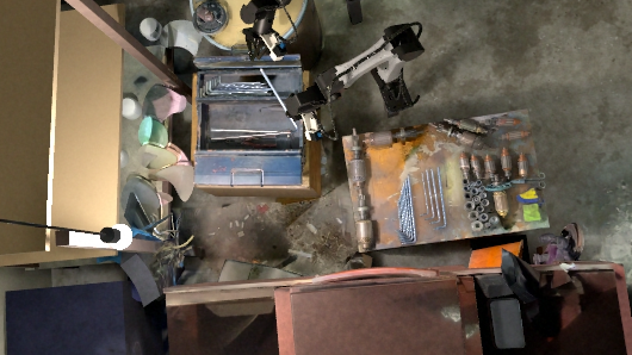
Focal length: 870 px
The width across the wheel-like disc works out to 12 cm.
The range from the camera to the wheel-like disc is 291 cm.
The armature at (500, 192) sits 280 cm from the camera.
